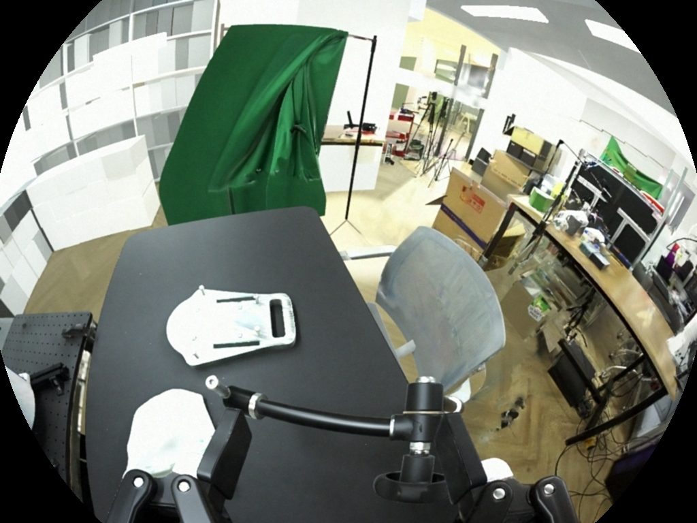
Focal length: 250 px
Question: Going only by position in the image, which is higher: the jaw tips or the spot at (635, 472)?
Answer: the jaw tips

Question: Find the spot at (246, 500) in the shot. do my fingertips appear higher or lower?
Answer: higher

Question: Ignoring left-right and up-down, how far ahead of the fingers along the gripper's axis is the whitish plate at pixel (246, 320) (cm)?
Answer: approximately 33.4 cm

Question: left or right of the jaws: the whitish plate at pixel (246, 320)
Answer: left

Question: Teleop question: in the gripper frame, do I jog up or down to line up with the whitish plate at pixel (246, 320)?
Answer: down

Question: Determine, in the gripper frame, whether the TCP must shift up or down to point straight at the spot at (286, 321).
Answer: down

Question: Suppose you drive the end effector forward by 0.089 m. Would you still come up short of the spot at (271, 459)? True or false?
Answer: true

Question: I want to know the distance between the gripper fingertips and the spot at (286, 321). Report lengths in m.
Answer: approximately 0.402 m

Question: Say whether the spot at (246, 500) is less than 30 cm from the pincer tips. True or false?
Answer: false

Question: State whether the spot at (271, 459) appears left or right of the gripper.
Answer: left

